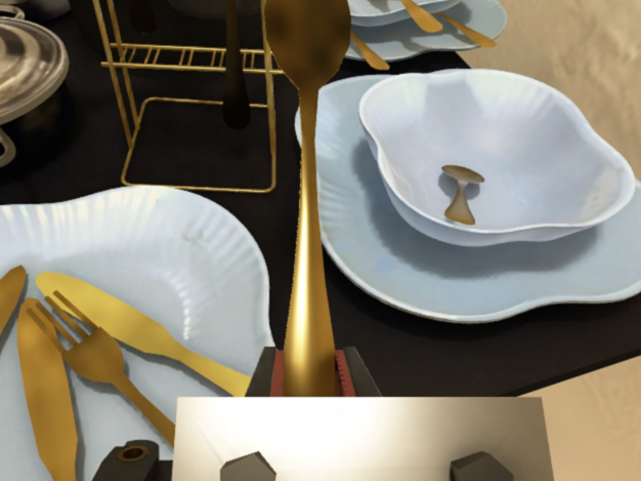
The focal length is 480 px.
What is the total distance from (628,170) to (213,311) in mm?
287

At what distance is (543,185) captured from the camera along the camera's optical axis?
371 millimetres

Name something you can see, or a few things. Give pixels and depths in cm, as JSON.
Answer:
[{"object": "large gold spoon", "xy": [302, 12], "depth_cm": 20.1}, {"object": "blue bowl", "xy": [525, 162], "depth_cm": 38.7}, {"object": "gold fork", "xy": [107, 356], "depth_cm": 25.4}]

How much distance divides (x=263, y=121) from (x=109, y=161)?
13.4 cm

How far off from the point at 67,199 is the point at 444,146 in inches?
11.76

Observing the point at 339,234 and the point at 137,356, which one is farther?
the point at 339,234

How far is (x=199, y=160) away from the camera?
0.381 metres

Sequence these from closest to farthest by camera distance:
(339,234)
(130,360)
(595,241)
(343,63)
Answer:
(130,360), (339,234), (595,241), (343,63)

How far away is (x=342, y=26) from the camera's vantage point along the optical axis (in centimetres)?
20.1

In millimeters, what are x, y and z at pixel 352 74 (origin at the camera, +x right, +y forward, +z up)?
(32, 476, 166)

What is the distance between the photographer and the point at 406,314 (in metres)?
0.309

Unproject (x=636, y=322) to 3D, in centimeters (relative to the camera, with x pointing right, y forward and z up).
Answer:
(20.5, 32.2, -5.3)

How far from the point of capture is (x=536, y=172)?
1.235 ft

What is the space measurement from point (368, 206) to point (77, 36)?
0.363 metres

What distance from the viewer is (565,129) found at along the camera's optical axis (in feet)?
1.211

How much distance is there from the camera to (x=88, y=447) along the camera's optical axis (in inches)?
9.39

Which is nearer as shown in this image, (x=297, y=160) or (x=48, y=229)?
(x=48, y=229)

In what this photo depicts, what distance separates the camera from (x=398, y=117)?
1.260 feet
